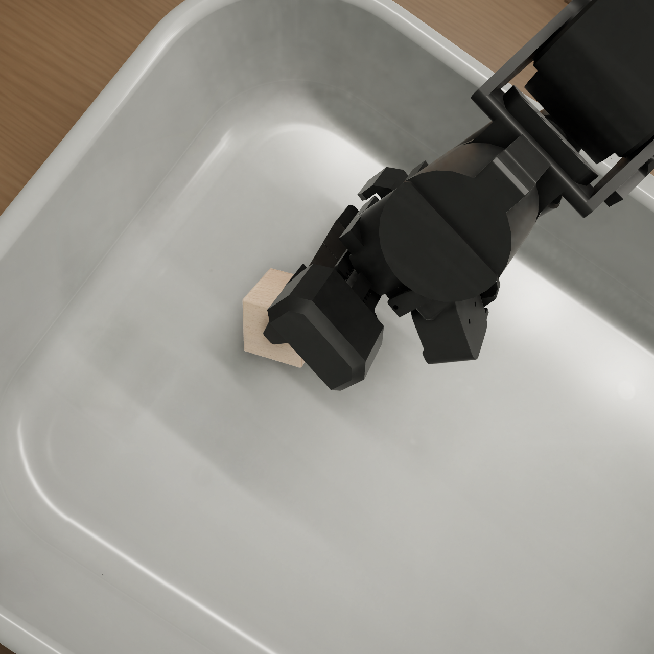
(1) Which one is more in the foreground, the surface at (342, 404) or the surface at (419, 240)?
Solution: the surface at (419, 240)
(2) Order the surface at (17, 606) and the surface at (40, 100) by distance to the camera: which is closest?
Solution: the surface at (17, 606)
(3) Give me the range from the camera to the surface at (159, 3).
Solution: 52.8 centimeters
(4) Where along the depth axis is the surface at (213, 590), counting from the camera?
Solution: 47.7 centimeters
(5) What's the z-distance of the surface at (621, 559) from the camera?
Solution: 51.9 centimeters
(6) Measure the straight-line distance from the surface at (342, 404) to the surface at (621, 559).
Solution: 25.7 centimeters
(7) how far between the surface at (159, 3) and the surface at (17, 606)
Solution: 45.5 centimeters
